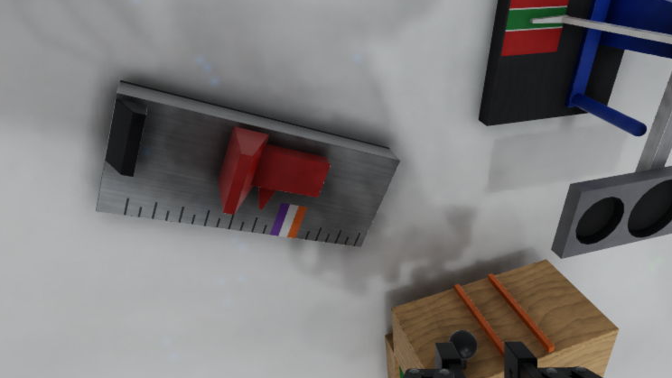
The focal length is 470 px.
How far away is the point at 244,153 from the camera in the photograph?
15.9cm

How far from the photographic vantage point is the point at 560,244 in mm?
185

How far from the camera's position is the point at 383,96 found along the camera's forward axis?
205 mm

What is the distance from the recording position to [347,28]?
0.611ft

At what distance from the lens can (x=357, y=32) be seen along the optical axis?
7.41 inches

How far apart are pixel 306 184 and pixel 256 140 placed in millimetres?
30

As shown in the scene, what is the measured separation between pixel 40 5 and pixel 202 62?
0.170 ft

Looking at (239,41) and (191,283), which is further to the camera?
(191,283)

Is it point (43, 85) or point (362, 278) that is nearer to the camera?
point (43, 85)

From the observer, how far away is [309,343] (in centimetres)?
27.2

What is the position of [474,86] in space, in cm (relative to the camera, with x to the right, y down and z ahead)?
(6.5, -4.8, 21.6)

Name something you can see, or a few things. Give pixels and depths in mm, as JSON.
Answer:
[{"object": "balance", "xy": [553, 45], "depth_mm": 207}]

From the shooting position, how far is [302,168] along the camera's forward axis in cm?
18.7

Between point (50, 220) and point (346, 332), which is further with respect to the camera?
point (346, 332)

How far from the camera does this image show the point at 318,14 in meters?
0.180

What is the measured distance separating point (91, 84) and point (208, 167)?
0.049 metres

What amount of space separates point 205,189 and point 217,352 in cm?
11.1

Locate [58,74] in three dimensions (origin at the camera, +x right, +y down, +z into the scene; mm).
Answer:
(-96, -40, 167)
